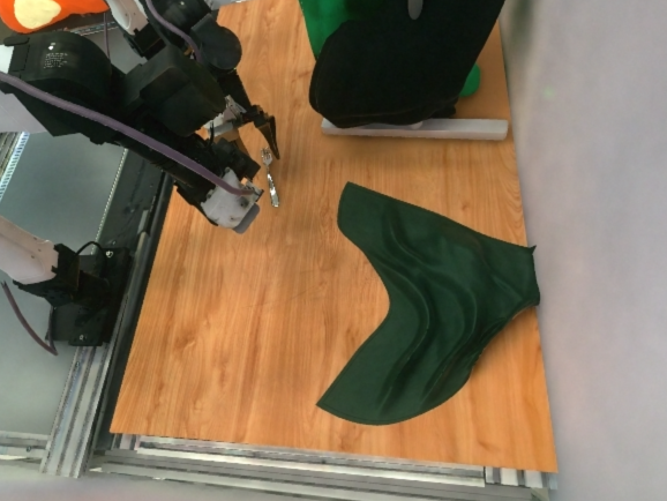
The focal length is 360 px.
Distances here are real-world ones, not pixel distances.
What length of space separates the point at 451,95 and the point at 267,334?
0.507 metres

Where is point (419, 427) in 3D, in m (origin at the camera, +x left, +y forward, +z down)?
(-0.124, 0.494, 0.255)

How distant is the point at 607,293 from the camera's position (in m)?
0.311

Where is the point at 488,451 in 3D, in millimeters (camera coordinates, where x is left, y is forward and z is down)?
(-210, 461, 273)

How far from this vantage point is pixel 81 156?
94.5 cm

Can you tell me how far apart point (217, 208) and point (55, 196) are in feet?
2.397

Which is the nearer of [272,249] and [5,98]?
[5,98]

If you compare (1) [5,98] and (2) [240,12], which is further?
(2) [240,12]

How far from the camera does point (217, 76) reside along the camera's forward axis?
602 mm

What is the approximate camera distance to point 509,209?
59.7 centimetres

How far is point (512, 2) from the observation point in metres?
0.652

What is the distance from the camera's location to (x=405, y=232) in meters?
0.625

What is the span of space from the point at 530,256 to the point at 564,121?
0.687 ft

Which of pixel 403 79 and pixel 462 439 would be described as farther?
pixel 403 79

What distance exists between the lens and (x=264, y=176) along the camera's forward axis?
2.518 feet

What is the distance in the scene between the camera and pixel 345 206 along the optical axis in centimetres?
68.2

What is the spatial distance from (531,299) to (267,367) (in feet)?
1.393

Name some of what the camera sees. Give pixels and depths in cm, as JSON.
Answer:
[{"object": "dark green napkin", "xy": [447, 314], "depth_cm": 54.8}]
